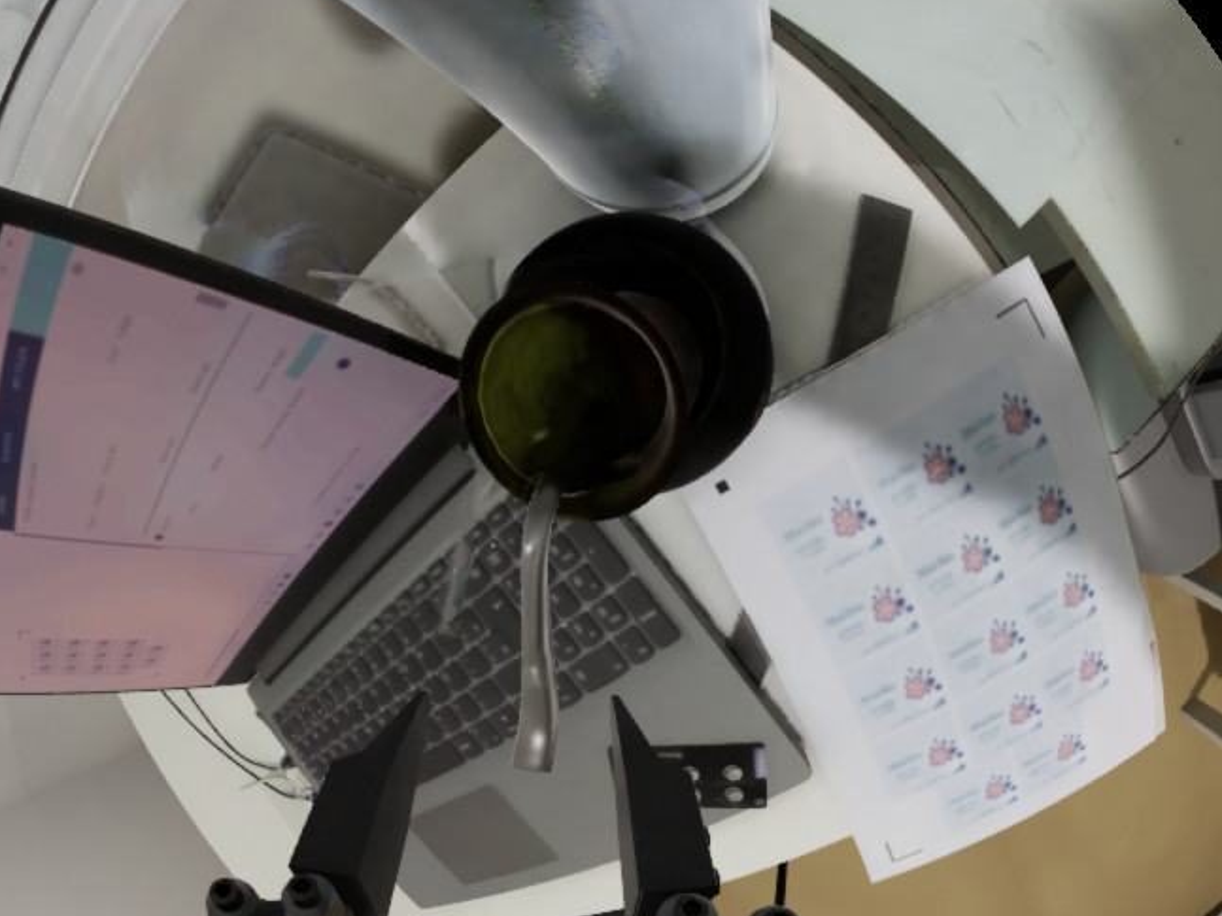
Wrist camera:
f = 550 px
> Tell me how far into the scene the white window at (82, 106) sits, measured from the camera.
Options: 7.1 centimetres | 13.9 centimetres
13.9 centimetres
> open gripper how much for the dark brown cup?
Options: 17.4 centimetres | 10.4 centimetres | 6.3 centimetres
10.4 centimetres
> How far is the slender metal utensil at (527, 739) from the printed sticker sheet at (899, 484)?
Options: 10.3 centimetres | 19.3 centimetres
19.3 centimetres
